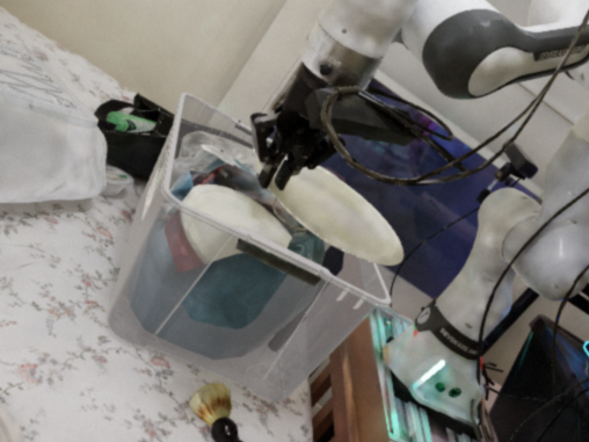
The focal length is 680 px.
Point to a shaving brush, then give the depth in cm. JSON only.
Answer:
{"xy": [224, 432], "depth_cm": 93.6}

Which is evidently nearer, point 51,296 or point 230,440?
point 230,440

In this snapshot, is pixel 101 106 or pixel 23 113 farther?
pixel 101 106

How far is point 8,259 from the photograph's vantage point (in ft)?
3.36

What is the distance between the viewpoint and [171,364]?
104.9 centimetres

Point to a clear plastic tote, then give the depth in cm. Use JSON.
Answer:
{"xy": [327, 305], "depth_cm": 100.9}

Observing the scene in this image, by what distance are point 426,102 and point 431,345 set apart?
3.129 ft

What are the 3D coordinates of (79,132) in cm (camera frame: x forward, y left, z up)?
(116.4, 37.0, 15.2)

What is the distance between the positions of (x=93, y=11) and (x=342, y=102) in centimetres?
145.4

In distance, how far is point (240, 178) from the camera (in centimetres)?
123.7

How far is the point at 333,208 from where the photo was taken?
1.01 m

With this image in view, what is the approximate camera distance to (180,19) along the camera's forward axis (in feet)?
6.35

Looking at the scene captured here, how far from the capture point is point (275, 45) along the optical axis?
192.3 centimetres

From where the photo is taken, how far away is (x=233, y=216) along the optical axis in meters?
1.19

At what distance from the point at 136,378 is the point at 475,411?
0.68m

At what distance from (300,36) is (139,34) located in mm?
470

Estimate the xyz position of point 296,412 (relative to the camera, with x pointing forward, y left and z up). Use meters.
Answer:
(1.131, -0.003, -0.320)

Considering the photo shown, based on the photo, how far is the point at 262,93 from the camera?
1975 mm

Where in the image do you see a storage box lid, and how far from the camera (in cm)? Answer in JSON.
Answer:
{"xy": [48, 95], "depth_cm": 100.2}

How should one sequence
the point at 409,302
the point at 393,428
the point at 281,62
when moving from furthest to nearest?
1. the point at 409,302
2. the point at 281,62
3. the point at 393,428
